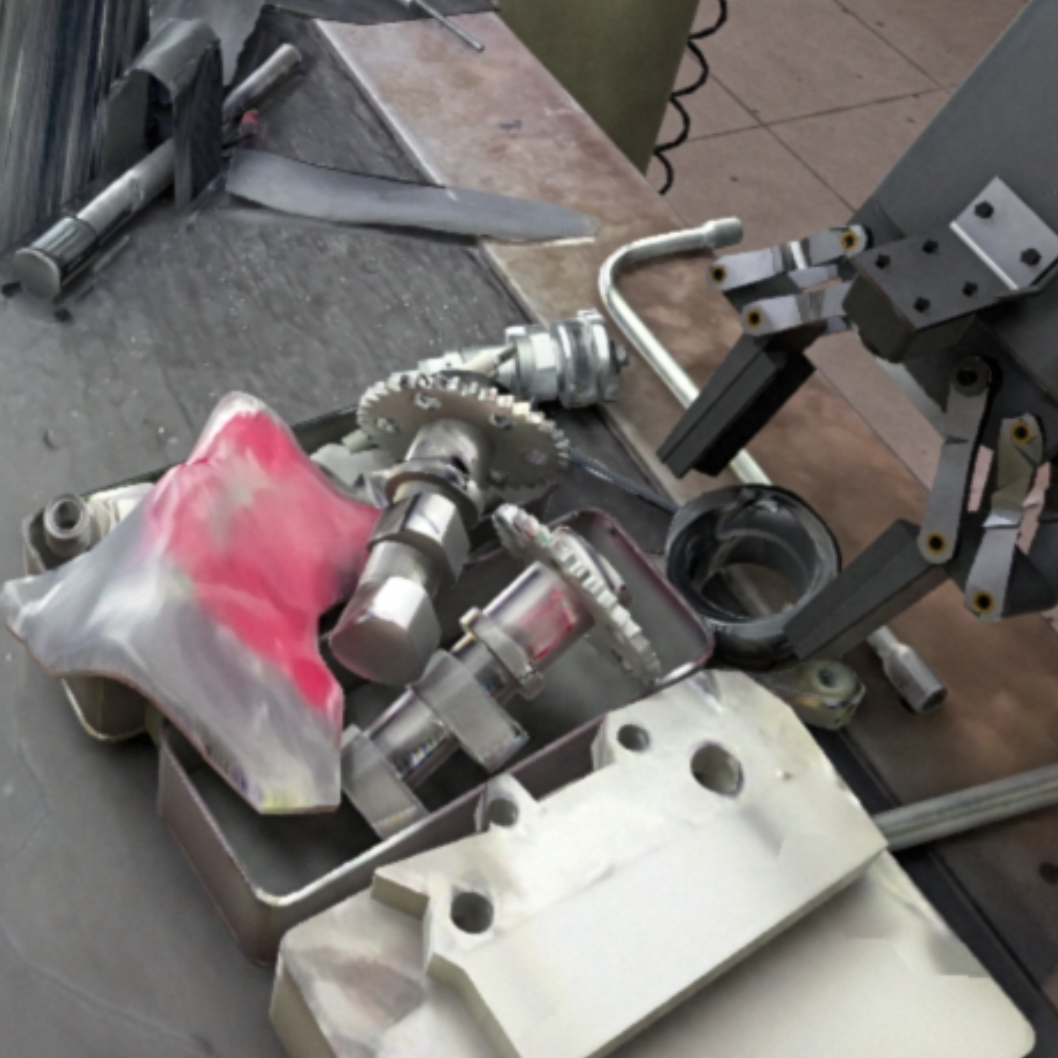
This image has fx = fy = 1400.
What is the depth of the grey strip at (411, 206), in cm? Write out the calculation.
Real size ≈ 16.0 cm
Edge pixels: (228, 174), (577, 236)
Size in pixels = √((577 - 228)² + (236 - 174)²) = 354 px
Distance from the camera = focal length × real size / size in pixels = 1400 × 16.0 / 354 = 63.3 cm
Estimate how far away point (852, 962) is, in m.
0.364
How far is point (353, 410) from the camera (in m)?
0.487
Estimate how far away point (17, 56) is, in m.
0.549
